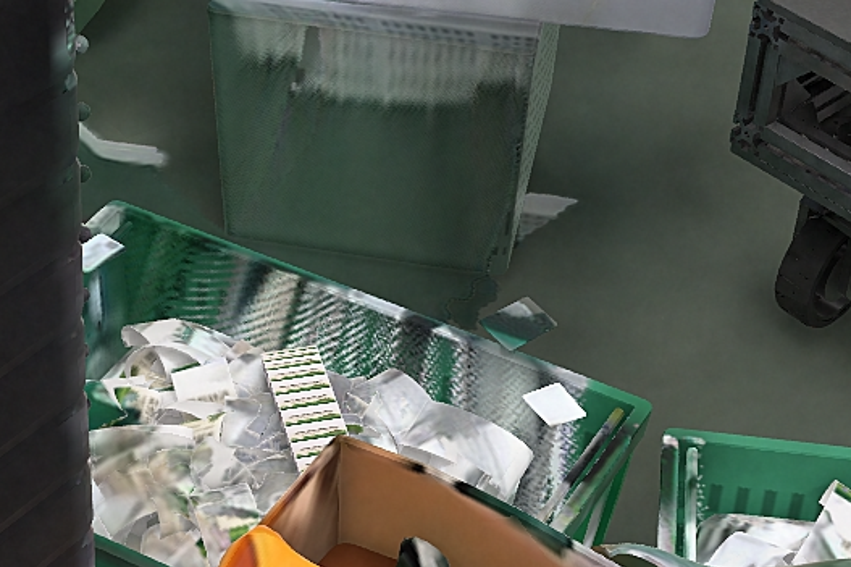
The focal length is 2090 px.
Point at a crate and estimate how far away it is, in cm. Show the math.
Position in the image: (312, 163)
Edge pixels: (216, 115), (536, 150)
Span in the image = √((536 - 216)² + (150 - 115)²) = 322 px
Physical span ≈ 35.1 cm
Distance from the camera = focal length · physical span / span in the image = 2090 · 35.1 / 322 = 227.8 cm
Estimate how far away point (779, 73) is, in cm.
205.7
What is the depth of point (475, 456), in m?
1.861
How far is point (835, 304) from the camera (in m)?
2.293
